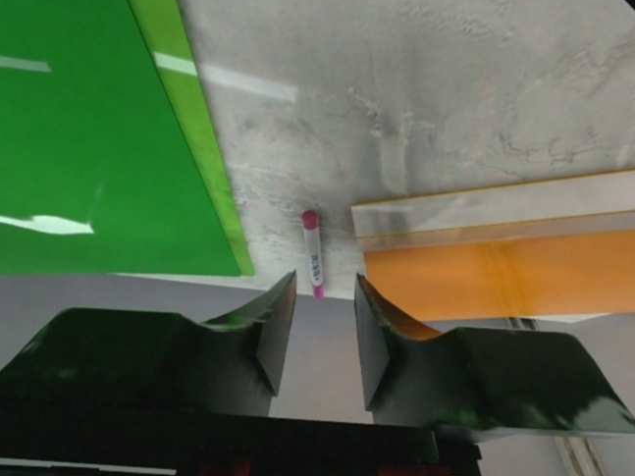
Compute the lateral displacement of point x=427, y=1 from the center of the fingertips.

3.0 cm right.

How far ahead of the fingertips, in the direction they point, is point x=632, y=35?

1.3 cm.

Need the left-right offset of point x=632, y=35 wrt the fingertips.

9.5 cm right.

